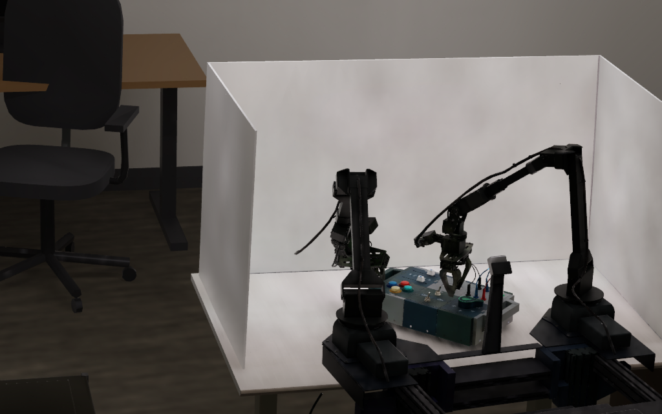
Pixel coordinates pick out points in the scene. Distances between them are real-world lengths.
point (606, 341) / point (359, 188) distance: 0.69 metres
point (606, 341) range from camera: 4.12 metres
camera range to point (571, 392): 4.14 metres
